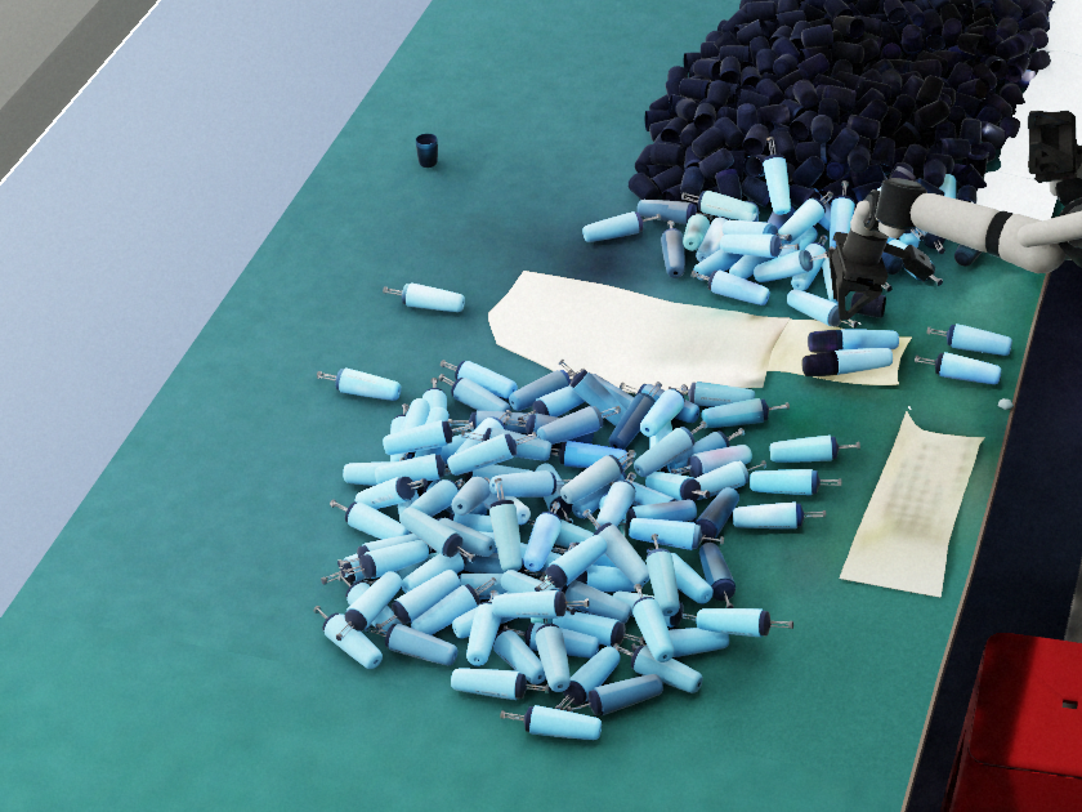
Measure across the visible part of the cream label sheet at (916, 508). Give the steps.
Actual size: about 12.1 cm
Edge pixels: (873, 494), (954, 521)
Size in pixels = sqrt((954 - 873)^2 + (521 - 494)^2) = 85 px
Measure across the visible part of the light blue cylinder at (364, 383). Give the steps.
Actual size: about 13.2 cm
Edge pixels: (317, 374), (400, 391)
Size in pixels = sqrt((400 - 317)^2 + (391 - 374)^2) = 85 px
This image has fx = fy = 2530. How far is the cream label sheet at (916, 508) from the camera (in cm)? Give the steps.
Distance = focal length * actual size / size in pixels = 2530 * 12.1 / 85 = 360.2 cm
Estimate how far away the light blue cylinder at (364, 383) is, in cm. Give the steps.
Distance = focal length * actual size / size in pixels = 2530 * 13.2 / 85 = 392.9 cm
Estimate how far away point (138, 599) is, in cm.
338.1
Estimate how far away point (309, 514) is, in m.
3.51
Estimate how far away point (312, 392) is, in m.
3.73
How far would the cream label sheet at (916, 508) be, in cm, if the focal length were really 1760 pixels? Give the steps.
Distance = focal length * actual size / size in pixels = 1760 * 12.1 / 85 = 250.5 cm
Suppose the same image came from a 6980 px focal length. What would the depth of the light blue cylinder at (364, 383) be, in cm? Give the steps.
Distance = focal length * actual size / size in pixels = 6980 * 13.2 / 85 = 1084.0 cm
